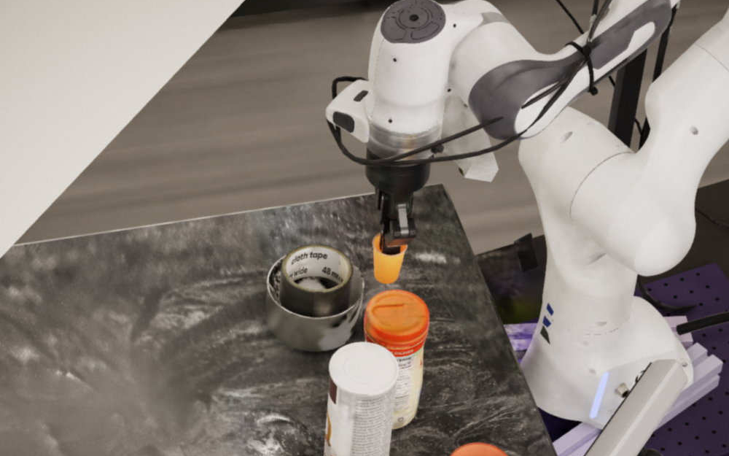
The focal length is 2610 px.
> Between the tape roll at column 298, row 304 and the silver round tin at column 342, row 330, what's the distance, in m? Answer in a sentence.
From the tape roll at column 298, row 304 to the silver round tin at column 342, row 330 it is 0.06 m.
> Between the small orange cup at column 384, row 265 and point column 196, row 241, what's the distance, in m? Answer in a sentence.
From the small orange cup at column 384, row 265 to point column 196, row 241 it is 0.33 m.
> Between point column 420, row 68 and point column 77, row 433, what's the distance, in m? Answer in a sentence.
From point column 420, row 68 to point column 77, row 433 it is 0.62 m.
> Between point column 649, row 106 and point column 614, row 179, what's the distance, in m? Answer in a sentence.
From point column 649, row 106 to point column 614, row 179 it is 0.10 m.
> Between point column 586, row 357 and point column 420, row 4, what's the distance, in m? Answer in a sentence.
From point column 586, row 357 to point column 420, row 4 it is 0.60 m.
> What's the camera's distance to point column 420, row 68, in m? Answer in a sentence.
Point column 420, row 68 sits 2.82 m from the camera.
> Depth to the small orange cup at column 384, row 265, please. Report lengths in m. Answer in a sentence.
The small orange cup at column 384, row 265 appears at a camera distance of 3.07 m.
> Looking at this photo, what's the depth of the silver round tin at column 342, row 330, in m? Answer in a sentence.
The camera is separated from the silver round tin at column 342, row 330 by 3.16 m.
